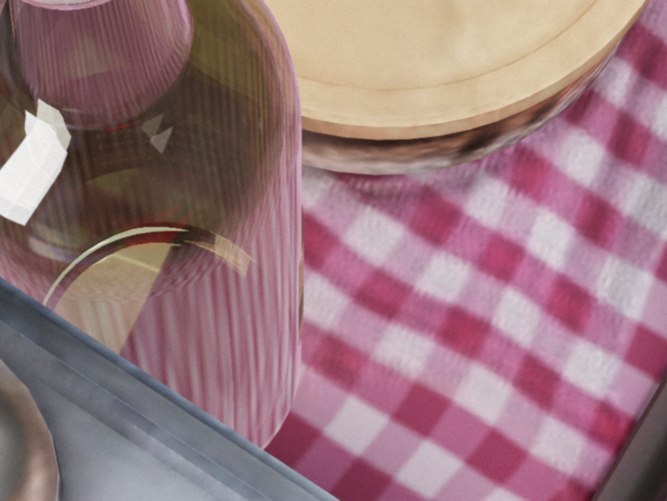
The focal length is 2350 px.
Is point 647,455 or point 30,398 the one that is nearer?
point 30,398

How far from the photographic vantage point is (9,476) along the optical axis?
12.75 inches

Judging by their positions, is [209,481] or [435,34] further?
[435,34]

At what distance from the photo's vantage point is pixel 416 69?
581mm

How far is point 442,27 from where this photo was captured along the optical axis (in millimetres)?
585

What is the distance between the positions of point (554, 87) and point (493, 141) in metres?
0.03

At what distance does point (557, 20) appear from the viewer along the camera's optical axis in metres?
0.59

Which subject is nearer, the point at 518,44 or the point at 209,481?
the point at 209,481

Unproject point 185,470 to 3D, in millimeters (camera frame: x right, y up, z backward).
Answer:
(-22, -32, -343)

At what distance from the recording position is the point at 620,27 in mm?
584

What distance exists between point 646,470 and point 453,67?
0.364 feet

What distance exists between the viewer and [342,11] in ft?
1.92

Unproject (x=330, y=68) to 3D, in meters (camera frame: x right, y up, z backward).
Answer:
(-0.001, 0.045, -0.581)

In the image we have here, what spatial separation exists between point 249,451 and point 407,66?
24.6 cm

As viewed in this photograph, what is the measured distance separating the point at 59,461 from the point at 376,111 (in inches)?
9.65

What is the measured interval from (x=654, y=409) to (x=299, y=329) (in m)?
0.10

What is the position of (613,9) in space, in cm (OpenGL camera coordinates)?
(7.0, 6.0, -58.5)

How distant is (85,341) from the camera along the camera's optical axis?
35.5 cm

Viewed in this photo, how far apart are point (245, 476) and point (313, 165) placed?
27.6cm

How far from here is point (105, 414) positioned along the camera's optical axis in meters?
0.34

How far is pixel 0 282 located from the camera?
35.8 centimetres
